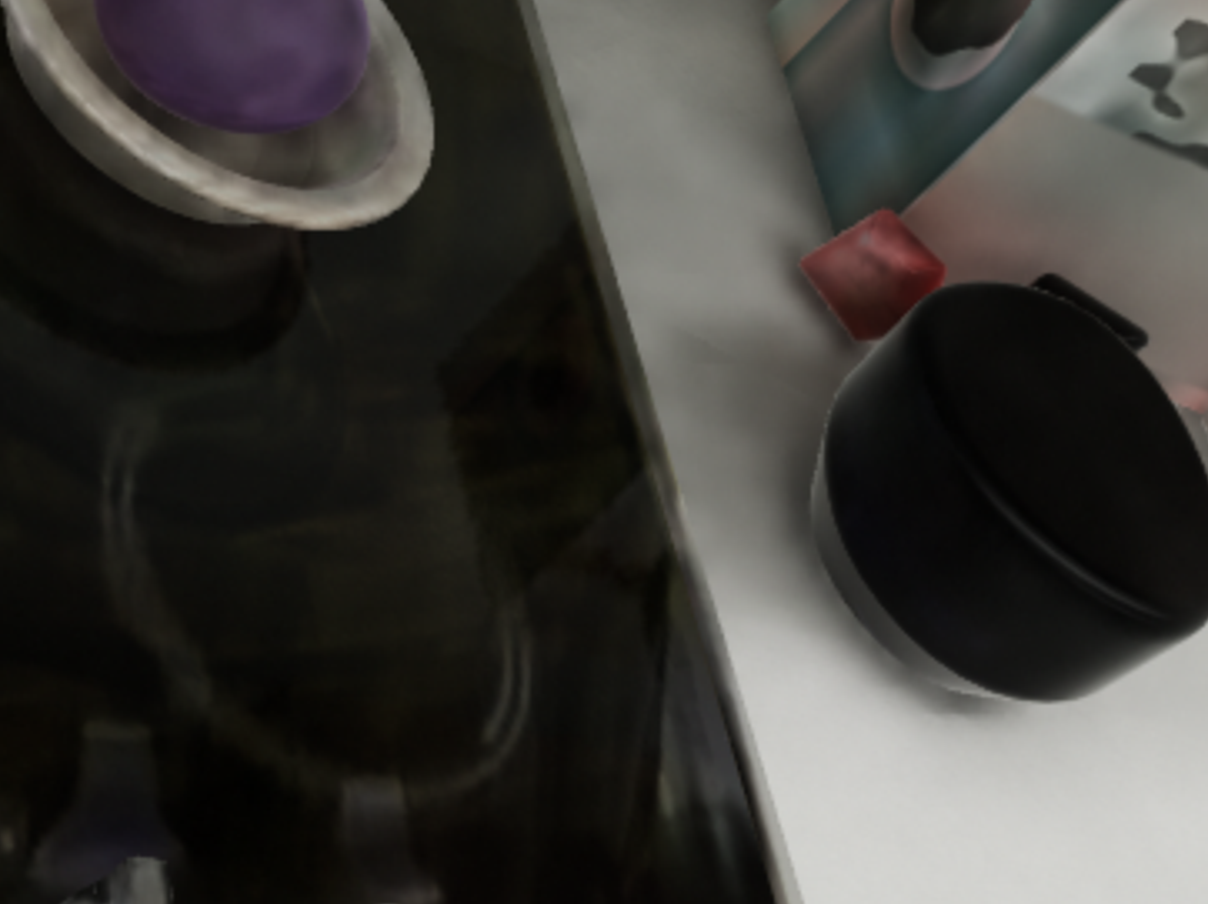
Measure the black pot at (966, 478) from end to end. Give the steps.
Actual size ≈ 13.8 cm
Edges: (921, 299), (1091, 695)
Apparent size = √((1091 - 921)² + (695 - 299)²) = 431 px
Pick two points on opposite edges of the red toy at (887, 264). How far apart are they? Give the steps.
Actual size ≈ 4.0 cm
Edges: (831, 306), (922, 240)
Apparent size = √((922 - 831)² + (306 - 240)²) = 112 px
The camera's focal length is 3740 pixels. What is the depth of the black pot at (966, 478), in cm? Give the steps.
Distance from the camera = focal length × actual size / apparent size = 3740 × 13.8 / 431 = 119.7 cm
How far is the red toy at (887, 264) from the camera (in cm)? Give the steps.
Distance from the camera = focal length × actual size / apparent size = 3740 × 4.0 / 112 = 133.6 cm
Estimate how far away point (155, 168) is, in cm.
107.7
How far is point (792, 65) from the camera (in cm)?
141.9
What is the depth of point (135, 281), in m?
1.10
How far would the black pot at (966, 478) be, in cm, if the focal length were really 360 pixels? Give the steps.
Distance from the camera = focal length × actual size / apparent size = 360 × 13.8 / 431 = 11.5 cm
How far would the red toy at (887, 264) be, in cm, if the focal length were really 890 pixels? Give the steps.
Distance from the camera = focal length × actual size / apparent size = 890 × 4.0 / 112 = 31.8 cm
